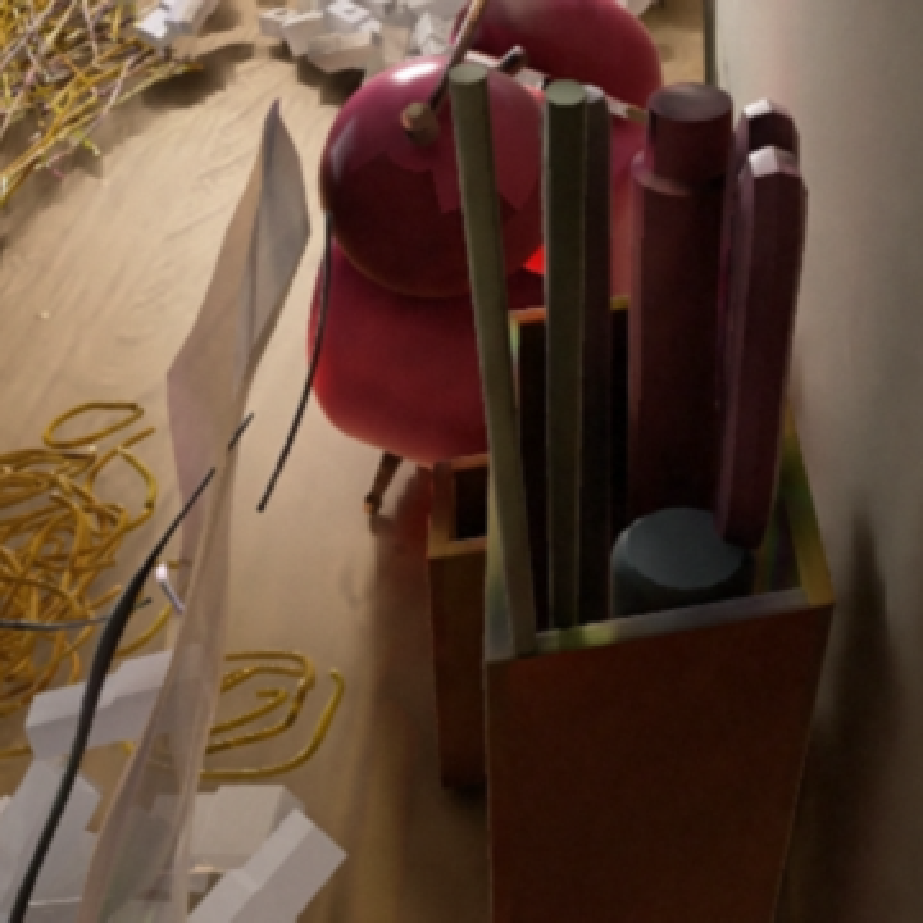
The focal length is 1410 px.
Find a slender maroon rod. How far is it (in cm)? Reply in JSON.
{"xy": [755, 403], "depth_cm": 15.8}
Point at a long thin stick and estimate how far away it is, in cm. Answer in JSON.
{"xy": [508, 478], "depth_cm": 13.9}
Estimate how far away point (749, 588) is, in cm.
17.2
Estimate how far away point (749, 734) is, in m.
0.175
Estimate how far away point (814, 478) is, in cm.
24.4
